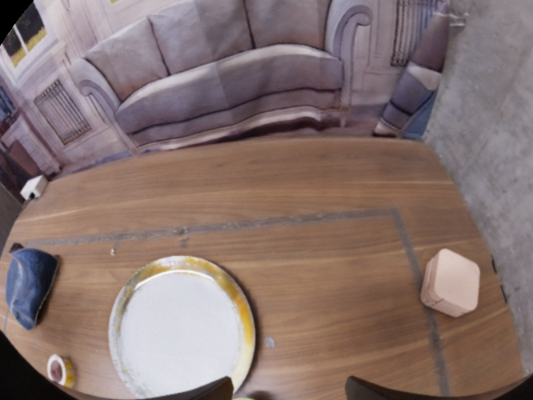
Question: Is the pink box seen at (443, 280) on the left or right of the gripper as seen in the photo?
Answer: right

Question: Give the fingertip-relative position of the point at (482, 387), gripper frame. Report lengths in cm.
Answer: 34.8 to the right, then 23.9 down, then 6.9 forward

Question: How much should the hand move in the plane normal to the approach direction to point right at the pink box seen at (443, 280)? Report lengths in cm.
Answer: 25.1 to the right, then 6.5 down

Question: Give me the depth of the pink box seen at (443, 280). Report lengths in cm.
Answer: 30.6

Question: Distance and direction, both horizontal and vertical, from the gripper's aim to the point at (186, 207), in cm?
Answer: 20.9 to the left, then 1.5 up

